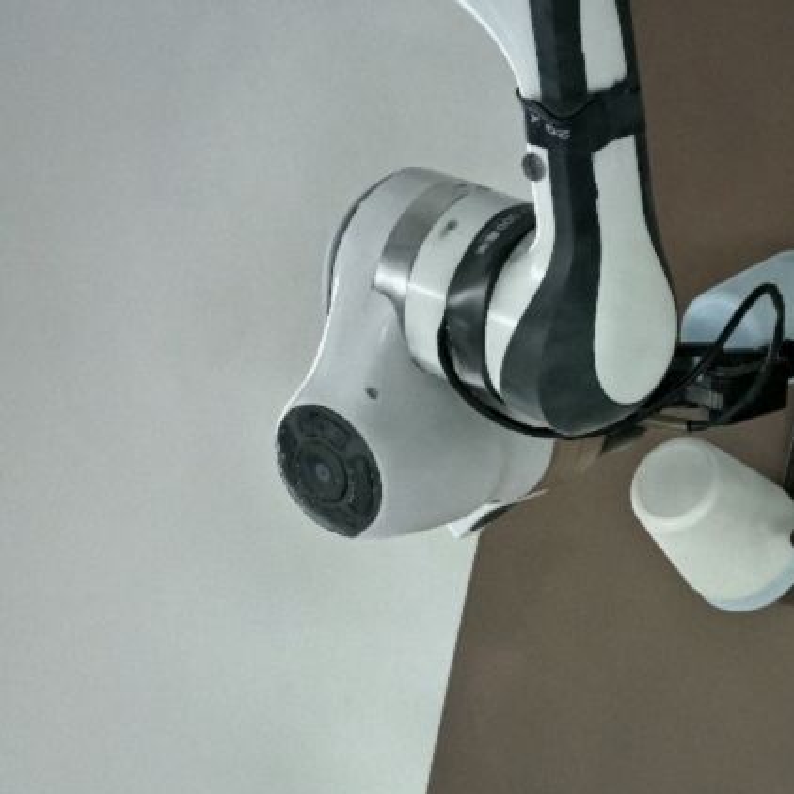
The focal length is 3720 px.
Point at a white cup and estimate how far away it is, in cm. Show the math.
Location: (674, 486)
Opposite edges: (651, 452), (775, 577)
Size in pixels = √((775 − 651)² + (577 − 452)²) = 176 px
Actual size ≈ 10.3 cm
Depth = focal length × actual size ÷ size in pixels = 3720 × 10.3 ÷ 176 = 217.7 cm
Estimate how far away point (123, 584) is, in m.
2.44
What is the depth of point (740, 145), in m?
2.22
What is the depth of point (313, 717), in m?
2.34
